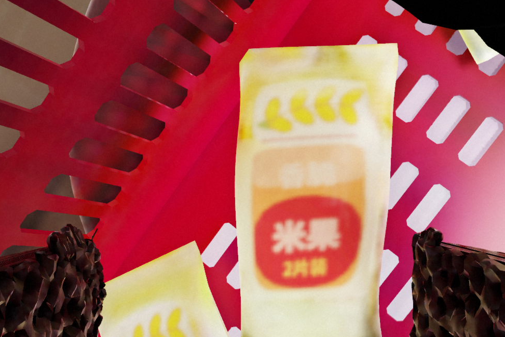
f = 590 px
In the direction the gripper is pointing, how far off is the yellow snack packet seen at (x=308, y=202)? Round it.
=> 0.05 m.
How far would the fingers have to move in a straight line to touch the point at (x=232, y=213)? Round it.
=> 0.09 m.
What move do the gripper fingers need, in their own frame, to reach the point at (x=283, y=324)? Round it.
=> Right: 0.01 m, down: 0.04 m, forward: 0.04 m.
